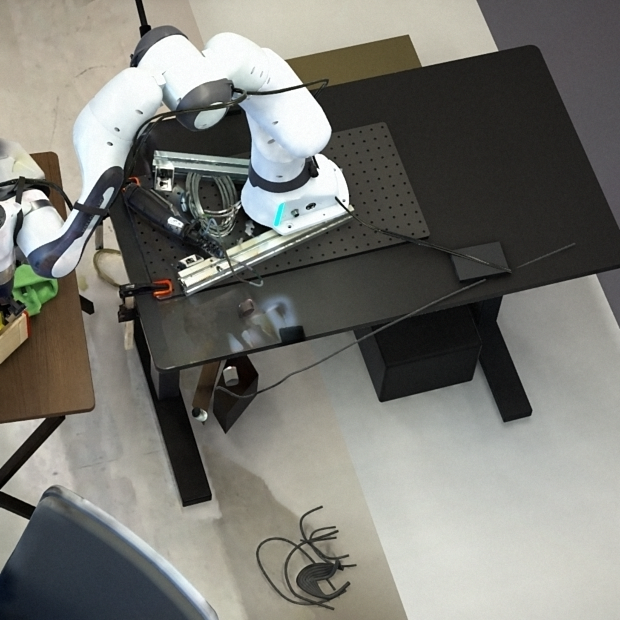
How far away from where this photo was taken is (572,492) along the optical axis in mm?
5182

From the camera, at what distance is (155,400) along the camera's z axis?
5.163m

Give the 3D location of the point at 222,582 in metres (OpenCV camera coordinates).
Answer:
(-0.198, 0.619, 5.002)

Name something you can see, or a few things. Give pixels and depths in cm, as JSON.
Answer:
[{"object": "cable", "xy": [261, 282], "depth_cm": 448.8}, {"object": "black cylinder", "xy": [155, 207], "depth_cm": 459.0}]

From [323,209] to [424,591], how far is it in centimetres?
98.0

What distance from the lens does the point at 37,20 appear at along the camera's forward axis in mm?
5793

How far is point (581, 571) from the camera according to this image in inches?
199.91

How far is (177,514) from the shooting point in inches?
200.11

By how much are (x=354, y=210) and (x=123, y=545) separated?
3.411 ft

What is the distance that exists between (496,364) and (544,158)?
26.26 inches

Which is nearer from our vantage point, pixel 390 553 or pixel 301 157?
pixel 301 157

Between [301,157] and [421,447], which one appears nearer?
[301,157]

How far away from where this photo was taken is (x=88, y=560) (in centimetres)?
402.7

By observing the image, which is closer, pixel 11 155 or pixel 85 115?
pixel 85 115

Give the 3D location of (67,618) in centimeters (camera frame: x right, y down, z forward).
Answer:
(-45.9, 58.3, 417.0)

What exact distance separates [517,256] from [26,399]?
107.5cm

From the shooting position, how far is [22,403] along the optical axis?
440.5 cm

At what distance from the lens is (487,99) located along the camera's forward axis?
4.862 m
